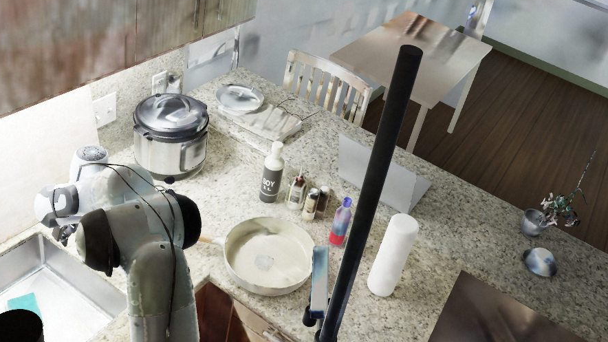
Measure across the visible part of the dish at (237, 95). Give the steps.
Actual size ≈ 18.7 cm
Opposite edges: (215, 95), (264, 100)
Apparent size = sqrt((264 - 215)^2 + (100 - 95)^2) = 49 px
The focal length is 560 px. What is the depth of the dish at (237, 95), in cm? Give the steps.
Depth = focal length * actual size / apparent size = 560 * 18.7 / 49 = 213.7 cm
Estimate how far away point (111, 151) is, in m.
1.983
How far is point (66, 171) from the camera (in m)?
1.722
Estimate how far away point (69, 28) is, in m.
1.215
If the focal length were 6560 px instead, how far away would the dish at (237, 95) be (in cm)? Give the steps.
Depth = focal length * actual size / apparent size = 6560 * 18.7 / 49 = 2503.5 cm
